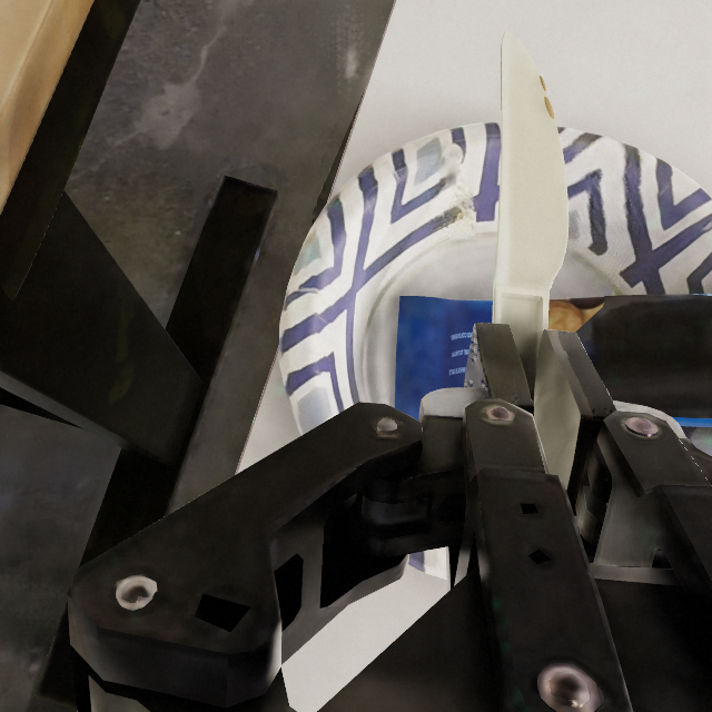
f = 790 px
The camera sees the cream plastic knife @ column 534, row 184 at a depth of 18 centimeters.
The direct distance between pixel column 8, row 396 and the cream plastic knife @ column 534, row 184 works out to 84 centimeters.
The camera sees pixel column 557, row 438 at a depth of 15 centimeters.
